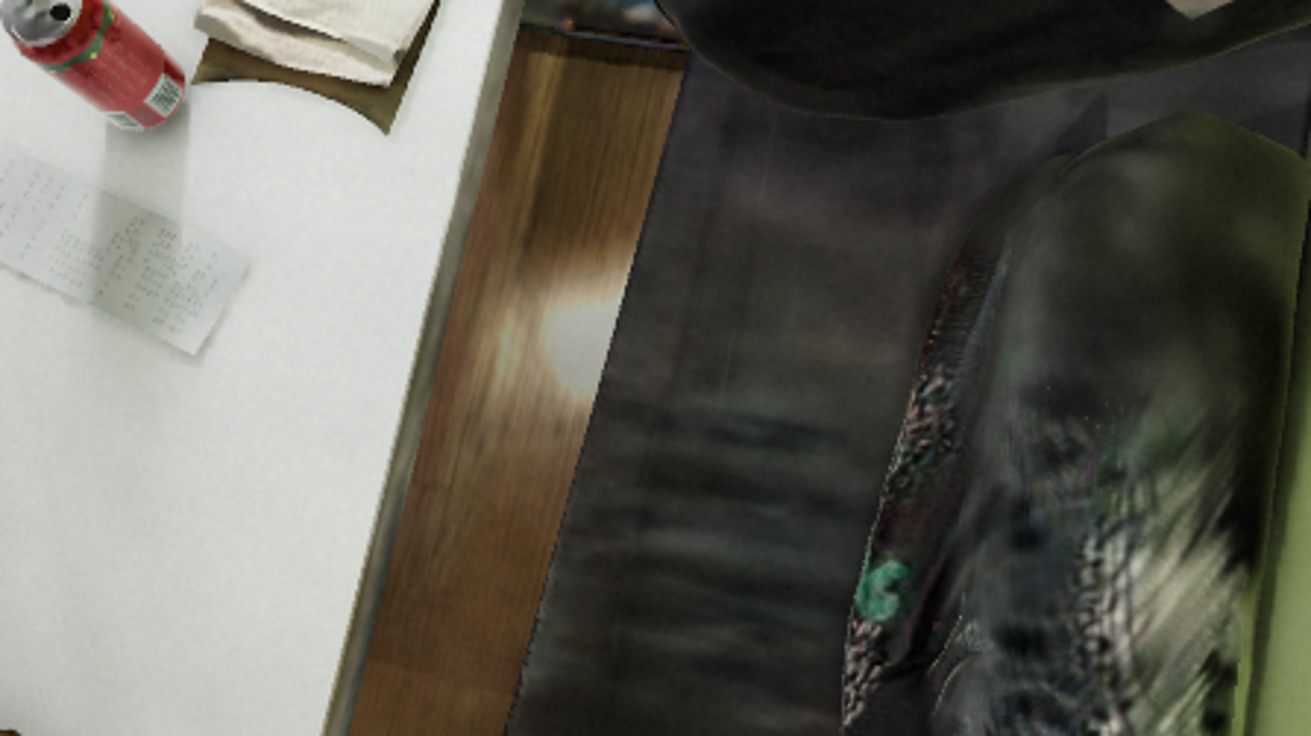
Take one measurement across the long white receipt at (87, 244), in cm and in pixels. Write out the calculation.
True size ≈ 7.8 cm
Opposite edges: (65, 292), (113, 193)
Size in pixels = √((113 − 65)² + (292 − 193)²) = 110 px
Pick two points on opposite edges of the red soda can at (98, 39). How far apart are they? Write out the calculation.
True size ≈ 6.4 cm
Opposite edges: (61, 84), (123, 11)
Size in pixels = √((123 − 61)² + (84 − 11)²) = 96 px
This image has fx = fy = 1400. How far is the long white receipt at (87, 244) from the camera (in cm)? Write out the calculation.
Depth = focal length × true size / size in pixels = 1400 × 7.8 / 110 = 99.3 cm
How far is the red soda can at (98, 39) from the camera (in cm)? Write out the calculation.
Depth = focal length × true size / size in pixels = 1400 × 6.4 / 96 = 93.3 cm
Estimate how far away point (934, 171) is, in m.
1.131
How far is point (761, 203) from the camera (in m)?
1.149
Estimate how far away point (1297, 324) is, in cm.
96.4
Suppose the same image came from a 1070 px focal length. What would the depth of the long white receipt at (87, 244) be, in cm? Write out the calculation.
Depth = focal length × true size / size in pixels = 1070 × 7.8 / 110 = 75.9 cm
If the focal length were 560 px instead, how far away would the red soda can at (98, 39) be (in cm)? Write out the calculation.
Depth = focal length × true size / size in pixels = 560 × 6.4 / 96 = 37.3 cm
